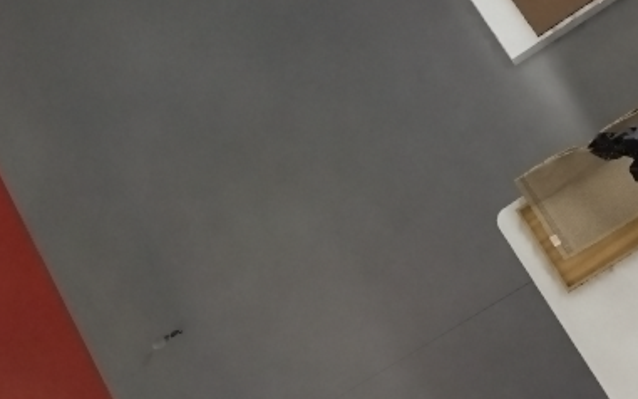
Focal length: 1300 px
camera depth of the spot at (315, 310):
4.44 m
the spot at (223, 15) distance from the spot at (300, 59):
0.35 m
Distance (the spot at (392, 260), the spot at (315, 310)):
0.32 m
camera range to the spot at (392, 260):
4.39 m
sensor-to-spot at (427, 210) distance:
4.39 m
